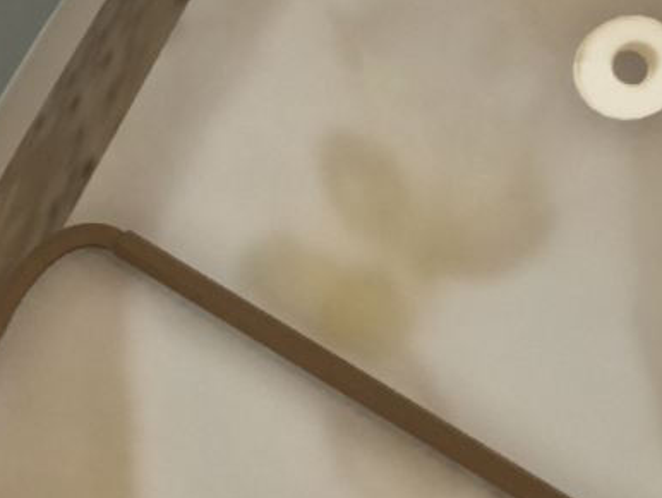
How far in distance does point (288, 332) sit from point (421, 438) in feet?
0.061

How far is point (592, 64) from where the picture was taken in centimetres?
52.3

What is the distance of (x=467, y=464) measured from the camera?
1.669 ft

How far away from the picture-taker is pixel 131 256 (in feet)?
1.690

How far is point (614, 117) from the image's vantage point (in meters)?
0.524

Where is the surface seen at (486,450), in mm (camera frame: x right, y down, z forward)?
(17, 22, 508)

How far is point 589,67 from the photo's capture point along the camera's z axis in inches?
20.60

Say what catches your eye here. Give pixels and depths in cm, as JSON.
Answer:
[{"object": "white washer", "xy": [645, 33], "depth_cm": 52.5}, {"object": "thin brown rod", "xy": [366, 387], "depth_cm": 51.0}]

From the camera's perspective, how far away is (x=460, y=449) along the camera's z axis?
508mm

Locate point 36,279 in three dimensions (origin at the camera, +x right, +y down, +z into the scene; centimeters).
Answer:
(-3.3, 0.3, 51.5)

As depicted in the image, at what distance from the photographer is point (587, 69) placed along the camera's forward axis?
52.3cm

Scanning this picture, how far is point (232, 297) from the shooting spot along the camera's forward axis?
51.3 cm
